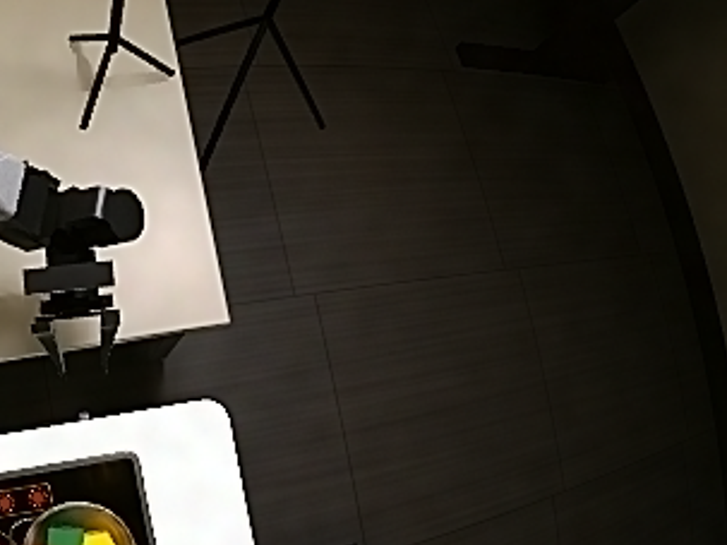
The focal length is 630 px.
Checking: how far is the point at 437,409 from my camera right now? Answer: 1.46 m.
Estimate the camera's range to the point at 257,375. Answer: 1.30 m.
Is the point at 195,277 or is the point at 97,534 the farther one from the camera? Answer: The point at 195,277.
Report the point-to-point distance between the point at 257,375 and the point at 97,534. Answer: 0.74 m.
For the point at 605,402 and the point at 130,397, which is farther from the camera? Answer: The point at 605,402.
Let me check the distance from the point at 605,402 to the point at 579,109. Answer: 0.95 m.
